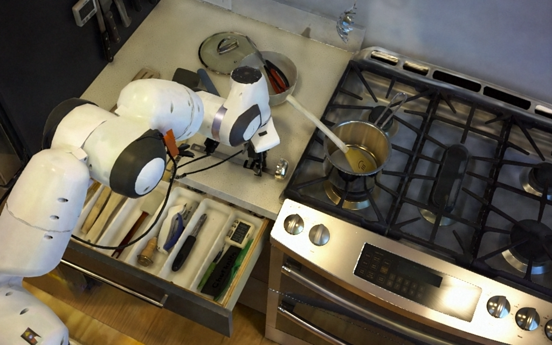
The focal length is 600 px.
The depth of the steel pot located at 381,149 is 1.5 m.
The image puts the surface at 55,232 at a depth of 0.9 m.
Seen from the camera, the gas stove located at 374,227 lies at a depth of 1.5 m.
